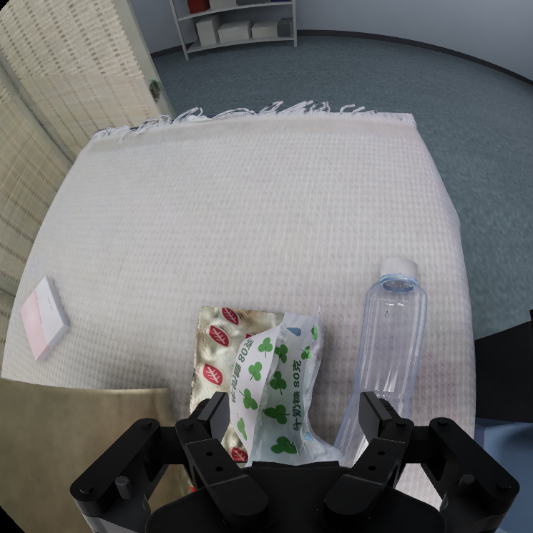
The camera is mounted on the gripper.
Exercise: find the lateral displacement from the fingertips to the spot at pixel [273, 426]. I need it in centimeters.
Answer:
left by 1.4
In which direction and by how much should the end effector translate sideways to align with the spot at pixel [314, 416]? I need it in centimeters.
Answer:
right by 2.0
Teleop check: in the wrist view, should I jog up or down to line up with the spot at pixel [111, 325], and how far? I need it in centimeters.
Answer:
up by 1.2
Looking at the image, how far left or right of the fingertips is the spot at pixel [111, 325]? I need it in centimeters.
Answer:
left by 22.5
How much more forward travel do the fingers need to be level with the spot at pixel [273, 426]? I need it in centimeters.
Answer:
1.4
If the end effector travels 5 centimeters straight along where it's pointed, does it stop short of the spot at pixel [314, 416]? Write 1 for yes and 0 for no.
Answer:
1
how far forward along the tool axis is the spot at pixel [111, 325] relative to the finger tips
I need it in centimeters.
Answer:
12.7
